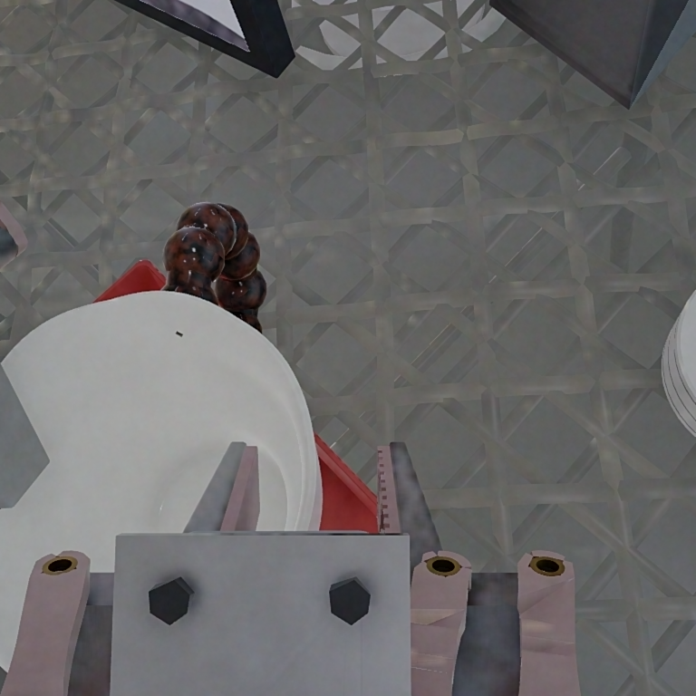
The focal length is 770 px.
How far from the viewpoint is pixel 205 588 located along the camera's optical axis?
70 millimetres

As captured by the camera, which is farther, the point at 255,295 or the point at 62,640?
the point at 255,295

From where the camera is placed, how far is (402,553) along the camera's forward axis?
7.1cm

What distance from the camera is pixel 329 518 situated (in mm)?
285

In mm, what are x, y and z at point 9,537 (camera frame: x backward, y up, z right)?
(-229, -56, -101)

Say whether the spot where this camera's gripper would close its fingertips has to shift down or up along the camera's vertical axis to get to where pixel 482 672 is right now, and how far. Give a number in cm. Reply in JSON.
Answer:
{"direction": "down", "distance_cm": 2.3}

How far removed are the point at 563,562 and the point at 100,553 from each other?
170 mm

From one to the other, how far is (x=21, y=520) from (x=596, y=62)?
0.280 m

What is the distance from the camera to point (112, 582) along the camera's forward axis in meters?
0.139

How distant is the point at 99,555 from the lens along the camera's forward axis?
0.832 ft

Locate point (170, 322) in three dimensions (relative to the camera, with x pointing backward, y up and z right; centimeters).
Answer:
(-22.9, 0.8, -5.3)

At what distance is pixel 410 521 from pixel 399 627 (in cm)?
9.2

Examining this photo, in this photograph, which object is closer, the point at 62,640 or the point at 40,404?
the point at 62,640

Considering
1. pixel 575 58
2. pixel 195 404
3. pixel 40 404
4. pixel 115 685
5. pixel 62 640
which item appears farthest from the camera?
pixel 575 58

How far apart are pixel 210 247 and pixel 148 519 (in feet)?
0.370

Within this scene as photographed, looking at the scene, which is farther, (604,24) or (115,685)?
(604,24)

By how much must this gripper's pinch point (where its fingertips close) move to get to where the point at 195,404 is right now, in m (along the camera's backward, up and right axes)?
(-0.062, 0.015, -0.044)

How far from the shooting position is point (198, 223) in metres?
0.239

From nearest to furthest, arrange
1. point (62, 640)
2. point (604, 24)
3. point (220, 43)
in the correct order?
point (62, 640), point (604, 24), point (220, 43)

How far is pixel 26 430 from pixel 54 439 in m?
0.036

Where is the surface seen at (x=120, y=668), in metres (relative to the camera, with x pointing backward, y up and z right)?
(-0.069, -0.029, -0.020)

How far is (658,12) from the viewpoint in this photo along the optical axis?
0.288 m

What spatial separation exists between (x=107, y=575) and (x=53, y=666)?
0.030 m

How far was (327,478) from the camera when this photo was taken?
0.290m

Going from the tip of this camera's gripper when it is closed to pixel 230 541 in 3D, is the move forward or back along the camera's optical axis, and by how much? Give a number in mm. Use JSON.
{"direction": "back", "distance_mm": 131}

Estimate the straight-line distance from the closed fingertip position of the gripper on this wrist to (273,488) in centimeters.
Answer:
8.8

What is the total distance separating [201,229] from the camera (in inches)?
9.31
